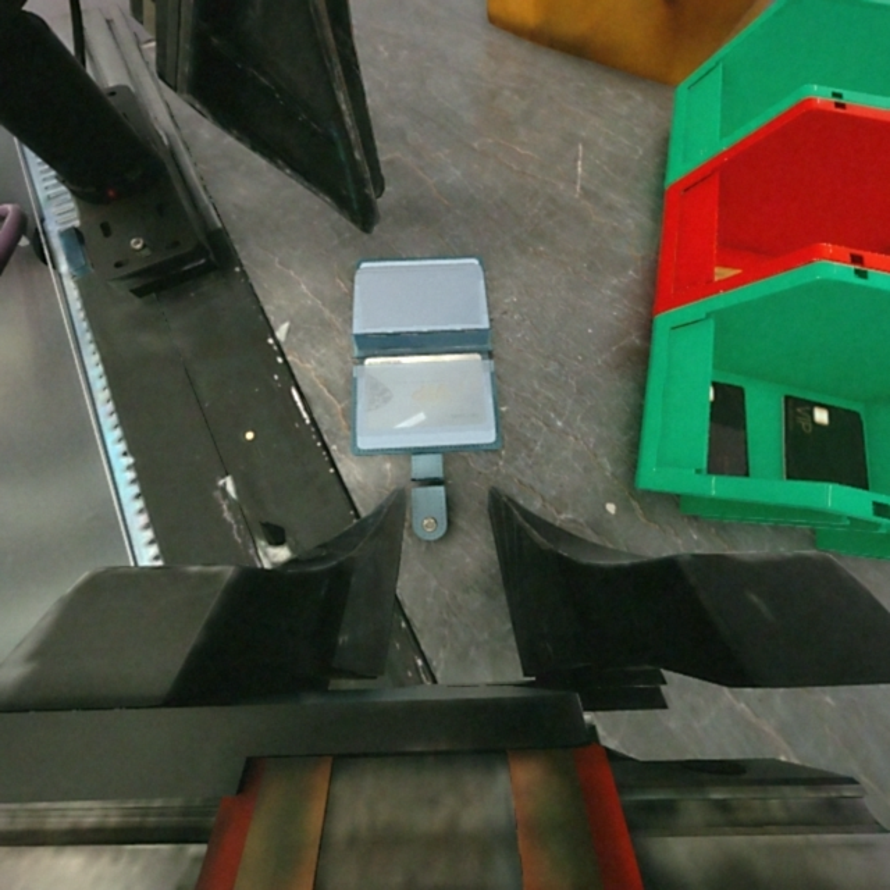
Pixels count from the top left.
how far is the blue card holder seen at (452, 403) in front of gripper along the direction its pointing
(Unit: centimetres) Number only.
6.8

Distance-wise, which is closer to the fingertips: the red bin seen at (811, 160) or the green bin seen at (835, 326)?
green bin

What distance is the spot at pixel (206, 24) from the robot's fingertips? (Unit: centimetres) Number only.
19.5

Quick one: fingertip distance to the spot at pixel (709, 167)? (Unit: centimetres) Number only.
28.8

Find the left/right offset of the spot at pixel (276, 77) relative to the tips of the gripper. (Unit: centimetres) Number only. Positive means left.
6.8

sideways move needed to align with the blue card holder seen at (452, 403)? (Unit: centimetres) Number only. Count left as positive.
-0.7

